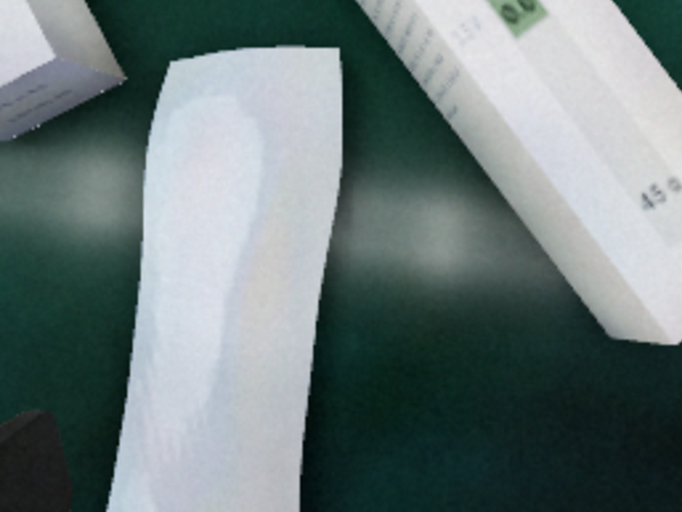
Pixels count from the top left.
If I drew a straight line from the surface at (489,343) to the white packet at (226,160), how long would it be? Roughly is fine. 0.10 metres
From the camera, how far is the white packet at (226,160)? Roughly is fine. 0.22 metres
Is the distance from the camera to the surface at (468,454) greater than the distance to the surface at (611,67)? Return a boolean. true
Which of these is closer to the viewer: the surface at (664,303) or the surface at (356,322)? the surface at (664,303)
